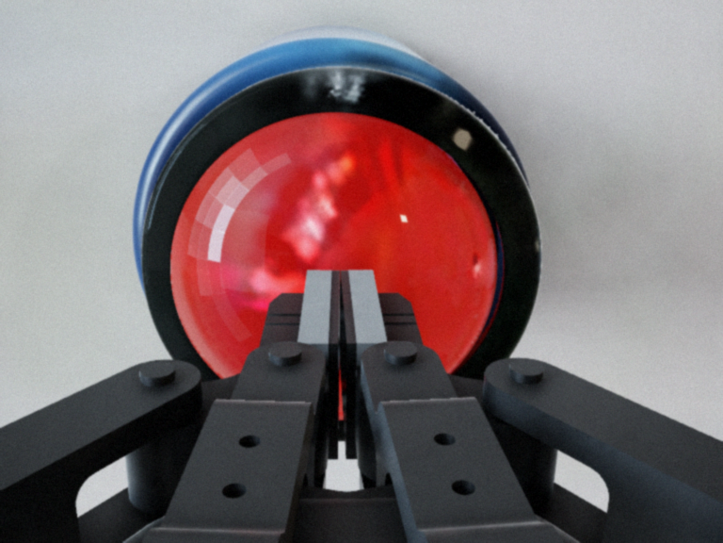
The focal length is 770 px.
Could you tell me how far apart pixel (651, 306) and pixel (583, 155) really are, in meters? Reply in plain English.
Between pixel (651, 306) and pixel (583, 155), the distance is 0.071 meters.
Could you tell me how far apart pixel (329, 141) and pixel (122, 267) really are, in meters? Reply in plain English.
Between pixel (329, 141) and pixel (122, 267), the distance is 0.155 meters.
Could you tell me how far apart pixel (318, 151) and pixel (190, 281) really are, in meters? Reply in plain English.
Between pixel (318, 151) and pixel (190, 281), the distance is 0.043 meters.
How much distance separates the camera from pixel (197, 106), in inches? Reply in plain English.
In this image, the depth of pixel (197, 106) is roughly 7.6 inches.
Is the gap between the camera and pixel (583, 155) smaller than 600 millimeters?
Yes.
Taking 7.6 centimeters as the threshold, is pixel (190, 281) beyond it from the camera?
Yes.
